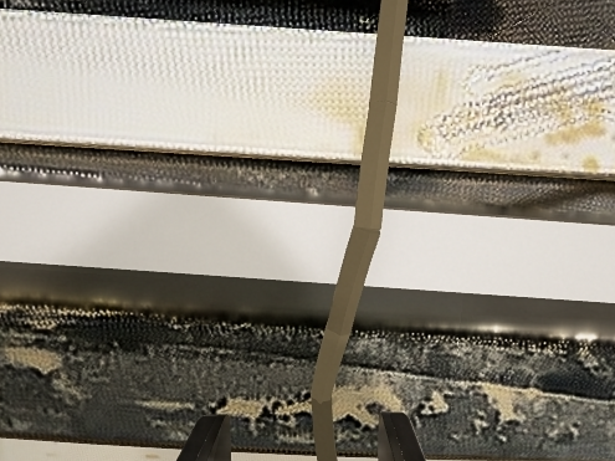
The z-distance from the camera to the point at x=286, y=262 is 113 millimeters.
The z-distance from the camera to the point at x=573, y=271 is 110 millimeters.
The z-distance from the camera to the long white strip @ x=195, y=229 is 113 millimeters.
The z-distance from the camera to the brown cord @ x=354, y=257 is 94 millimeters.
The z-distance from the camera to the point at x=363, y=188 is 90 millimeters.
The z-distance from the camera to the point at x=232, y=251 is 114 millimeters.
